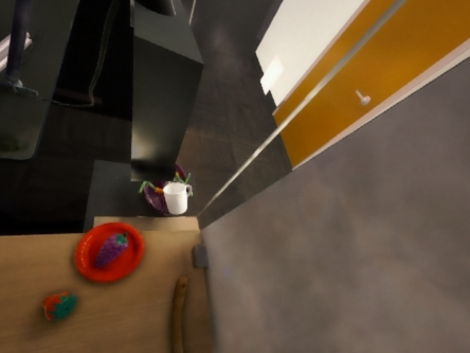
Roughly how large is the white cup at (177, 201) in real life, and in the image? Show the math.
Physical size ≈ 10.6 cm
Edges: (177, 183), (177, 214)
Size in the image = 214 - 183 = 31 px
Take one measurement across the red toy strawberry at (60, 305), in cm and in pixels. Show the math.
Physical size ≈ 4.4 cm
Edges: (58, 294), (63, 317)
Size in the image = √((63 - 58)² + (317 - 294)²) = 24 px
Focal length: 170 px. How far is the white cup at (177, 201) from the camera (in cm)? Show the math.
Distance = focal length · physical size / size in the image = 170 · 10.6 / 31 = 58.1 cm
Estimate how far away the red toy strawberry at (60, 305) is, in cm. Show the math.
Distance = focal length · physical size / size in the image = 170 · 4.4 / 24 = 31.2 cm
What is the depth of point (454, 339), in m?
0.134
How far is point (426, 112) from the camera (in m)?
0.153
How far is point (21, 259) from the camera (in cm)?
33.8
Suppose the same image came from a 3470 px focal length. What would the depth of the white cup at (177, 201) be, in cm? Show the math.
Distance = focal length · physical size / size in the image = 3470 · 10.6 / 31 = 1186.5 cm
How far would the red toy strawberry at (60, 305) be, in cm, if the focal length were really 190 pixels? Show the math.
Distance = focal length · physical size / size in the image = 190 · 4.4 / 24 = 34.8 cm
